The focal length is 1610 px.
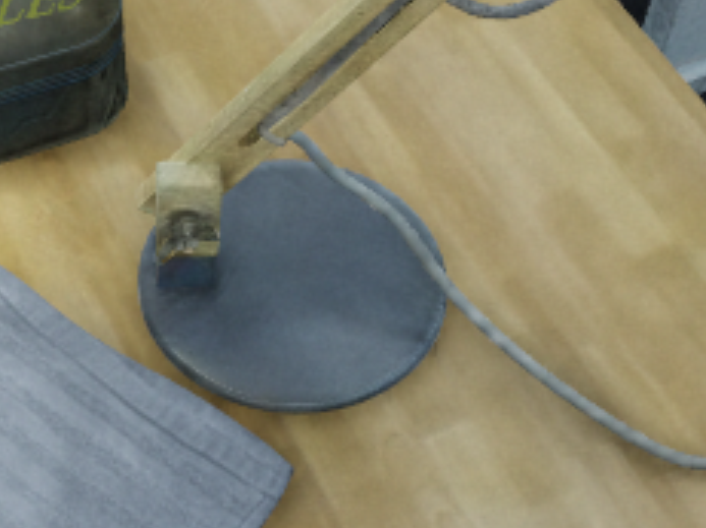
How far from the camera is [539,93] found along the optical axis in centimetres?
89.2

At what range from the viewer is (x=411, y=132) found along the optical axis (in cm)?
86.9

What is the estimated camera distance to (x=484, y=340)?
2.606 ft

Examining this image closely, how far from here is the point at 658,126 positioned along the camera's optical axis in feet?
2.899

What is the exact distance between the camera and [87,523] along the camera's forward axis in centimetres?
71.0

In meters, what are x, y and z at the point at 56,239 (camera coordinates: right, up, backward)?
(-0.151, 0.013, -0.809)

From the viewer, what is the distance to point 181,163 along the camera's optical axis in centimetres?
73.0

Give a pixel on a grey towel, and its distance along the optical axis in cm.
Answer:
(25, 483), 71.8 cm

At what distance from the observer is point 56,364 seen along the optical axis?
757mm

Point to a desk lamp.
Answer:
(307, 291)

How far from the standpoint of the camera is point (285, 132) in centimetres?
72.1
